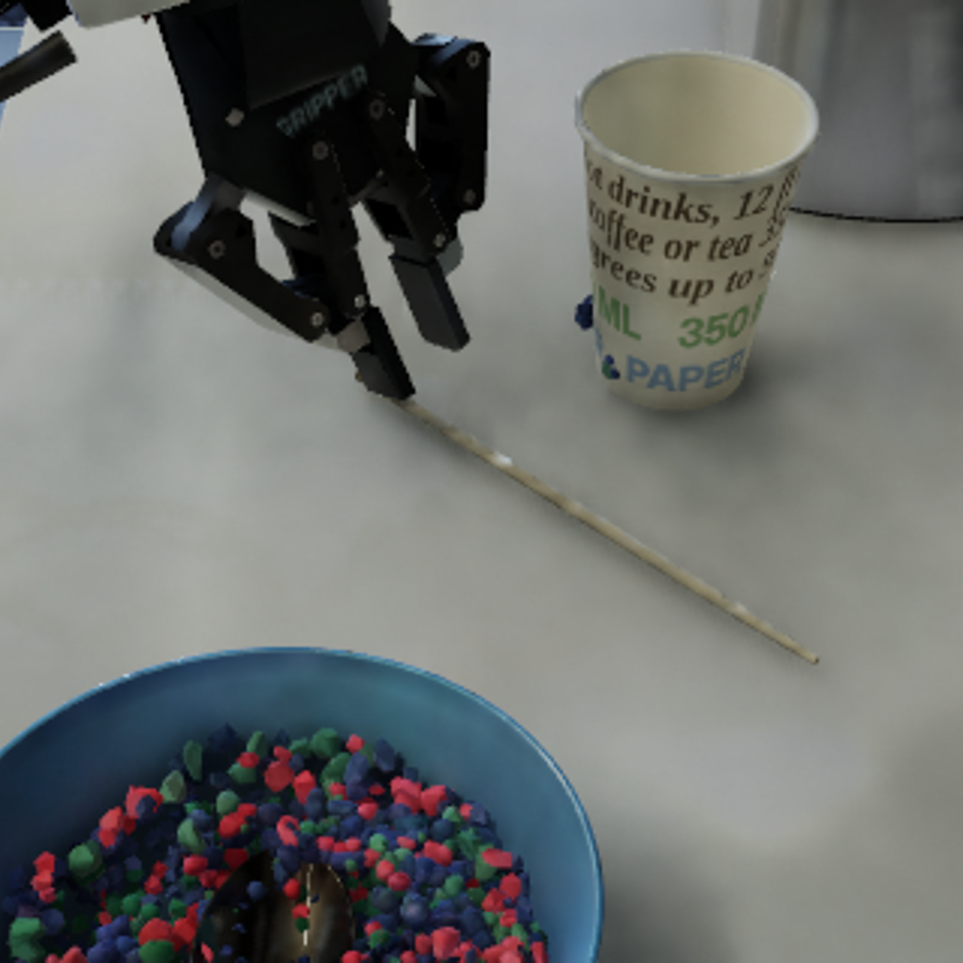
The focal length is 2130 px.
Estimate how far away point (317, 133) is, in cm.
68.1
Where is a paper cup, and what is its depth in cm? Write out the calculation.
Location: (678, 251)
Edges: (696, 51), (696, 408)
Apparent size = 408 - 51 = 357 px
Real size ~ 13.2 cm
Depth = focal length * real size / apparent size = 2130 * 13.2 / 357 = 78.8 cm
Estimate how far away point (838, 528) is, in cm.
76.0
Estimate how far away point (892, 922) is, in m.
0.628
